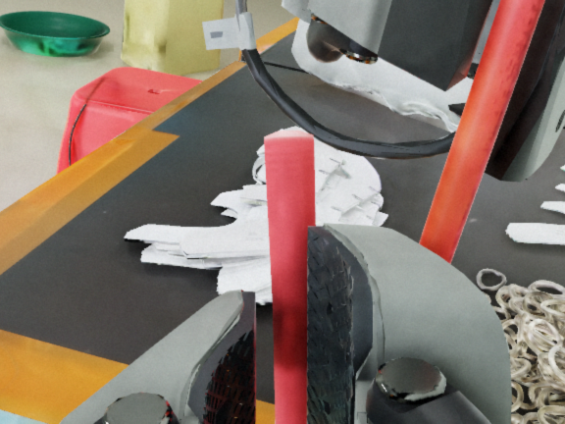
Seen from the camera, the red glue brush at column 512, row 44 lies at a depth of 108 millimeters.
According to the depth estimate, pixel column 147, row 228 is 485 millimeters from the camera.
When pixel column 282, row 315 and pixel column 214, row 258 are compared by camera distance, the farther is pixel column 214, row 258.
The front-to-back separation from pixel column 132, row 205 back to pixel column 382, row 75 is 224 millimeters.
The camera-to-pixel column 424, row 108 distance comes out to 695 millimeters.
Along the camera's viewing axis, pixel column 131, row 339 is 385 millimeters out.
